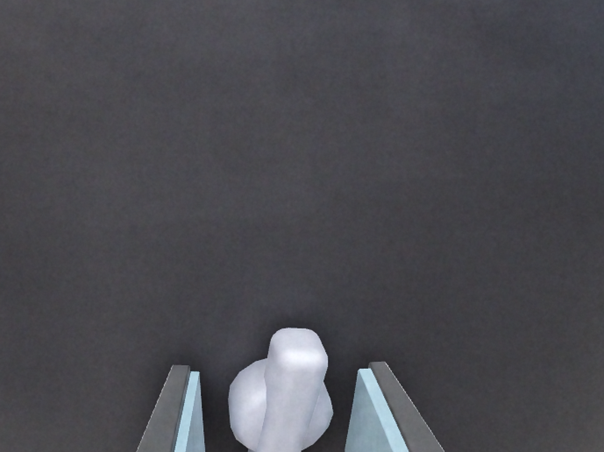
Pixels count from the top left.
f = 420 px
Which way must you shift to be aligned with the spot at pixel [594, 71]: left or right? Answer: right
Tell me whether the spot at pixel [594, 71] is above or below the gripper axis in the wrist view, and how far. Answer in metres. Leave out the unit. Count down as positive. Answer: -0.094
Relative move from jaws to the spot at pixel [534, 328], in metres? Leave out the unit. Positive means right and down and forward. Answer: [0.085, -0.013, 0.015]
